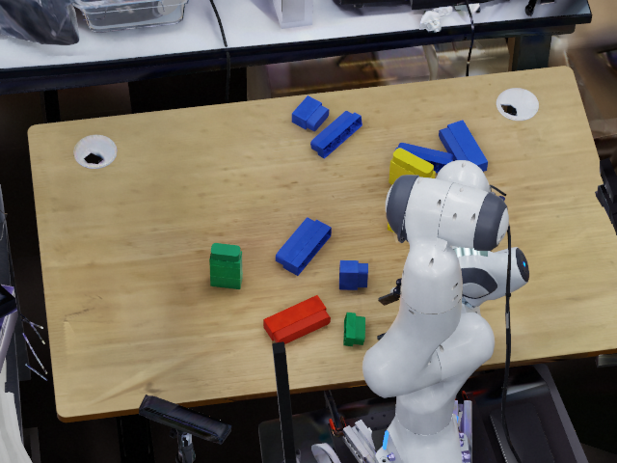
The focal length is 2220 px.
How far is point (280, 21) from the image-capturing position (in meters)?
4.969

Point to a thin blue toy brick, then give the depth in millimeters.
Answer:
(349, 124), 4817 millimeters

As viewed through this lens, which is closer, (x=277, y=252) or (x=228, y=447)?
(x=277, y=252)

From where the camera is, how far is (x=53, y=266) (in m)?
4.623

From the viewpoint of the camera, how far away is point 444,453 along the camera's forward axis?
4.252m

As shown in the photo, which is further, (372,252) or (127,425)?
(127,425)

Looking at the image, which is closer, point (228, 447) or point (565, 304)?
point (565, 304)

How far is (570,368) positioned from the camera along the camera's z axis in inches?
213.34

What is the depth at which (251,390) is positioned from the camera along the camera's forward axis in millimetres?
4448

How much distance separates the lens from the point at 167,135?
4.836 meters

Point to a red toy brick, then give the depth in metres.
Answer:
(287, 325), 4.505 metres

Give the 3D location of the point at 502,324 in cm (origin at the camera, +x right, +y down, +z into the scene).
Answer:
(39.9, 19.1, 455.1)

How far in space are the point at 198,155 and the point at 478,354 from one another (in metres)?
0.990

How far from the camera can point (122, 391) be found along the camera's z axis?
4.443 meters

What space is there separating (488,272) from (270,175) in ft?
2.313

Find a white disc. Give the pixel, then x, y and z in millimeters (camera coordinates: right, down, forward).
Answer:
(524,101), at (479, -287, 4904)

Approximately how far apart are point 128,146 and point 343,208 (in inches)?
19.48

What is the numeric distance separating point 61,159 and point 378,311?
2.571 ft

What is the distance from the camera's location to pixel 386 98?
4.907 meters

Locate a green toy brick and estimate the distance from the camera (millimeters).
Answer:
(354, 324), 4508 millimeters

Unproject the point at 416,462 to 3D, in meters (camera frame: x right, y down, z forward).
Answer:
(0.208, 0.443, 4.248)
